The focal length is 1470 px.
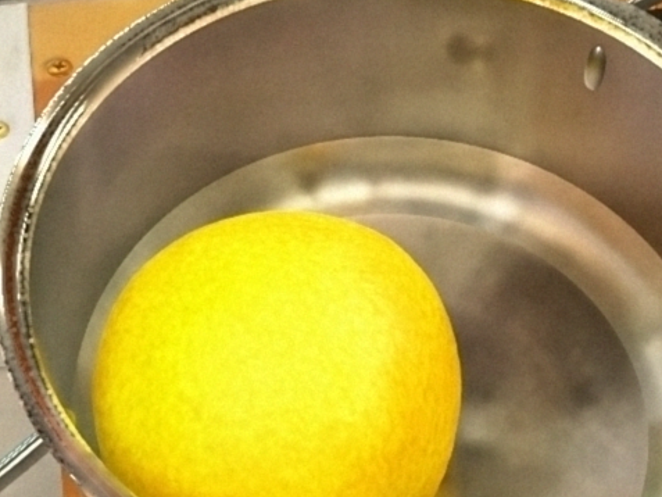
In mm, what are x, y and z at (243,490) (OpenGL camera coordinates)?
(-13, -35, -216)

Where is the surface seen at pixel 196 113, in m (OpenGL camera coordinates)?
(-0.025, 0.025, -0.274)

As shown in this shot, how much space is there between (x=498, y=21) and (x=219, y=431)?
9.8cm

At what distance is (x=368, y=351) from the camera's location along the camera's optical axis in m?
0.22

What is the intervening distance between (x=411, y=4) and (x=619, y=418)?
0.282 ft

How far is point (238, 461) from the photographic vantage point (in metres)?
0.21

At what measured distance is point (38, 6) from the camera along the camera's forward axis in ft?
1.33

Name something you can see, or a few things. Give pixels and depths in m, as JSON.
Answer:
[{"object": "silver pot", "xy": [362, 68], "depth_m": 0.283}]

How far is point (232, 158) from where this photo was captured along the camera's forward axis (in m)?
0.29

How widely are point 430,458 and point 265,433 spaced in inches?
1.22

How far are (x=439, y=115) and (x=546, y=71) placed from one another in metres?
0.03

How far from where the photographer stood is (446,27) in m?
0.27

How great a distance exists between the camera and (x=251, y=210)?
0.982 ft

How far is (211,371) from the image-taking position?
21.9 cm

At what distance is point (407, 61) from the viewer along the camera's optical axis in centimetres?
28.2
